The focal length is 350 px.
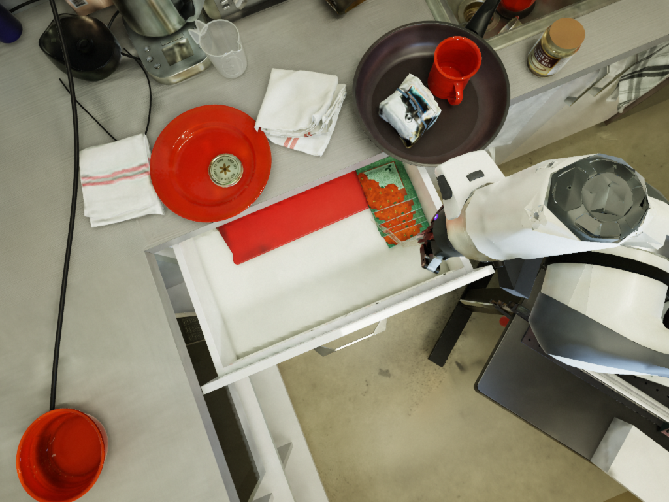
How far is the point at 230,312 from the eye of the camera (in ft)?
2.947

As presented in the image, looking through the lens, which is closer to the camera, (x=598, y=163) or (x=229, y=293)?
(x=598, y=163)

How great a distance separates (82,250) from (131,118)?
1.002 ft

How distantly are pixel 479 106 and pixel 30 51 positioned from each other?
3.368 ft

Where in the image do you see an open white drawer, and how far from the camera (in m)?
(351,280), 0.899 m

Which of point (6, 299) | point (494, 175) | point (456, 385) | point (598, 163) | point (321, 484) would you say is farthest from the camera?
point (456, 385)

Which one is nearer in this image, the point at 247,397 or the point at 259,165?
the point at 259,165

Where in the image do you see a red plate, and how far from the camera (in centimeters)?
(212, 127), 76.9 centimeters

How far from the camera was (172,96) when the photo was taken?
2.586 ft

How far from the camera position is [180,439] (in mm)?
689

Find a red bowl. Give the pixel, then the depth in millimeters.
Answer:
(44, 451), 678 millimeters

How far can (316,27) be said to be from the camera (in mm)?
800

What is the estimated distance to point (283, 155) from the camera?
760mm

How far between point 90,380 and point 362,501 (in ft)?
4.259

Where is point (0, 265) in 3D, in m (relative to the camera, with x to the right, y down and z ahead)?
(-0.709, 0.030, 0.749)

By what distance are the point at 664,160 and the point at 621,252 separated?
1.941 metres

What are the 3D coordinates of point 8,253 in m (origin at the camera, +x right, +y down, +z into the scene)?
(-0.693, 0.006, 0.751)

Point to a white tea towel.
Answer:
[123, 193]

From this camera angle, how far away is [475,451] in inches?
60.08

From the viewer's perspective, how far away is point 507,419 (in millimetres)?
1540

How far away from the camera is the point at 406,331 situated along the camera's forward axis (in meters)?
1.606
